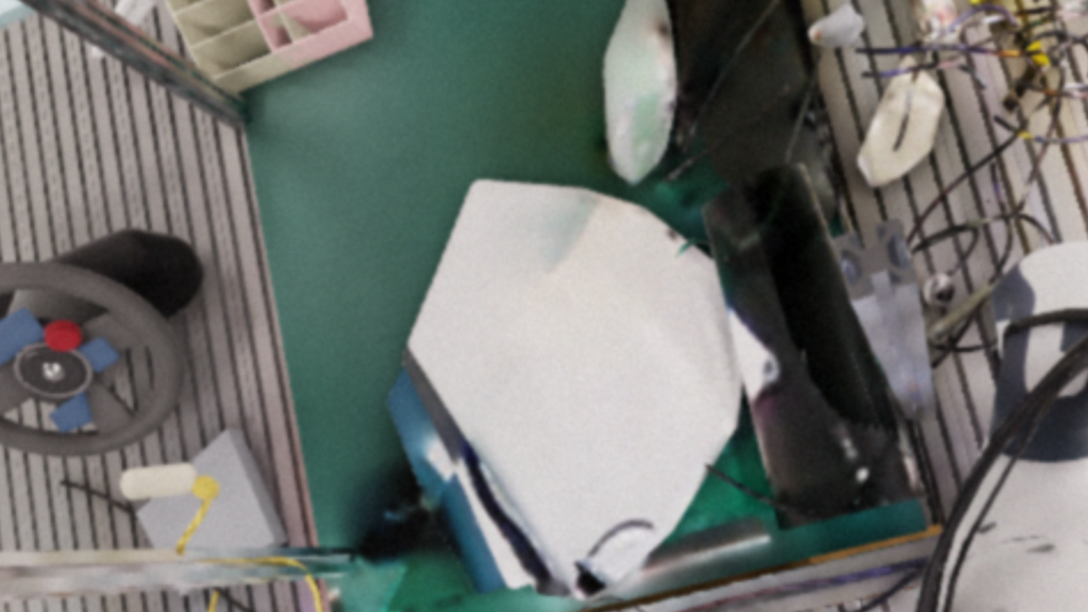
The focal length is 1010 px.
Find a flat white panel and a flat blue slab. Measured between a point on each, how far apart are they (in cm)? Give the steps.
Flat white panel: pixel (578, 309), depth: about 108.2 cm
Flat blue slab: pixel (408, 422), depth: about 114.3 cm
Difference across the image: about 23.0 cm
Depth difference = 114.3 - 108.2 = 6.1 cm
Straight-line distance = sqrt(difference across the image^2 + depth difference^2) = sqrt(23.0^2 + 6.1^2) = 23.8 cm
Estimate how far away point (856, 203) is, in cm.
103.2
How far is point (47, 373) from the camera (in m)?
1.09
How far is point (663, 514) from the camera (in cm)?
103.5
